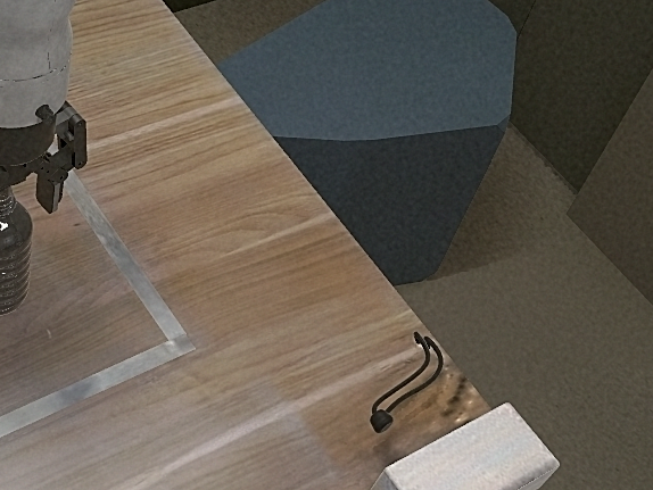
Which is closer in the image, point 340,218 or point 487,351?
point 340,218

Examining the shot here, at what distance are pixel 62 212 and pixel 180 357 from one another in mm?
191

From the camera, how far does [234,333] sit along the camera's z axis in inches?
42.85

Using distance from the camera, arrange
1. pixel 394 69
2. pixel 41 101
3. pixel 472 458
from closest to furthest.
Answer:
pixel 41 101 < pixel 472 458 < pixel 394 69

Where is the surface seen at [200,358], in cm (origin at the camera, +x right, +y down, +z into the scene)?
(-11.1, 10.0, 106.3)

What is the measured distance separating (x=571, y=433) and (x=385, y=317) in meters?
1.16

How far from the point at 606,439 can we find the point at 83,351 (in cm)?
139.6

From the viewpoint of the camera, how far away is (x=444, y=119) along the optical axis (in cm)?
200.0

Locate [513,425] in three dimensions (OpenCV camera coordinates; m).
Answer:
(0.160, 0.155, 1.038)

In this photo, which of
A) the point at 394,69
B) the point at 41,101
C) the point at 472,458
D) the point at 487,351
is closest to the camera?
the point at 41,101

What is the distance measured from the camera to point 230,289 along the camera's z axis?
111.9 cm

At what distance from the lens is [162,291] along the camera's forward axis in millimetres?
1099

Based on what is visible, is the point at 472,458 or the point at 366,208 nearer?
the point at 472,458

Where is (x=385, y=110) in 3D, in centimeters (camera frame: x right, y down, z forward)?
(9.5, -21.7, 198.2)

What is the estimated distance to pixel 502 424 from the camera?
40.80 inches

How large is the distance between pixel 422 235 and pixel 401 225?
0.230 feet

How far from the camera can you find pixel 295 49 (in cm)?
202.6

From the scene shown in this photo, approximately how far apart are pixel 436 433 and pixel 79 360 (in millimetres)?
320

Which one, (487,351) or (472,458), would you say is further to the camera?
(487,351)

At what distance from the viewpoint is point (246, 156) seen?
123.1cm

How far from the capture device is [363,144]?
1935 mm

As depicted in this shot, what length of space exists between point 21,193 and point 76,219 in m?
0.06

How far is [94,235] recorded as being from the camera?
1.12 meters
